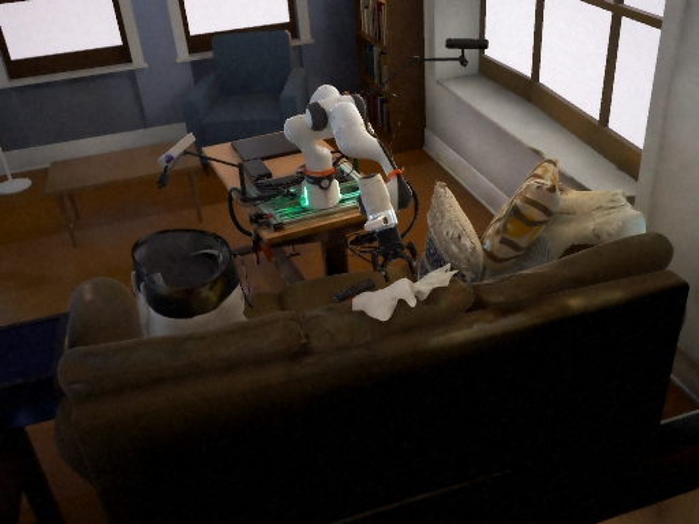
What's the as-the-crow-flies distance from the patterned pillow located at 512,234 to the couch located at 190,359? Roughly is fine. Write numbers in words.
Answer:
One hundred twenty centimetres.
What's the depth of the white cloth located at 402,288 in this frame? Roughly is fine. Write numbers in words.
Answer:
Two hundred two centimetres.
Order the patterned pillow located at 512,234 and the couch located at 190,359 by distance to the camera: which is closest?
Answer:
The couch.
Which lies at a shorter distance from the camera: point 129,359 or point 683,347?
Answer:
Point 129,359.
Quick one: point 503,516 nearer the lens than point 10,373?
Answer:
No.
